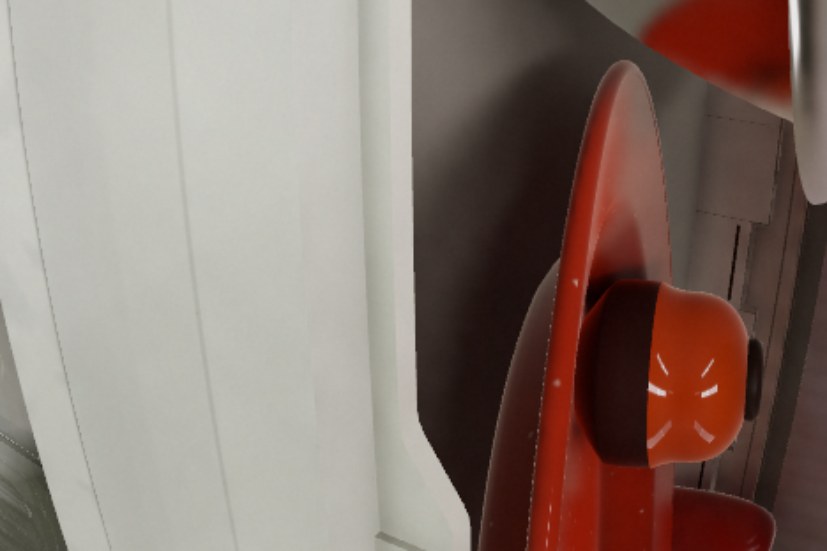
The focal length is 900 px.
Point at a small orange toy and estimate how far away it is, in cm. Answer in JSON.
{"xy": [674, 407], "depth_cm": 22.4}
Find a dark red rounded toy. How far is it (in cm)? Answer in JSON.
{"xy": [697, 528], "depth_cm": 37.3}
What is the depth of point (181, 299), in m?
0.09
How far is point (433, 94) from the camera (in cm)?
16.4
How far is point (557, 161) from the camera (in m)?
0.22
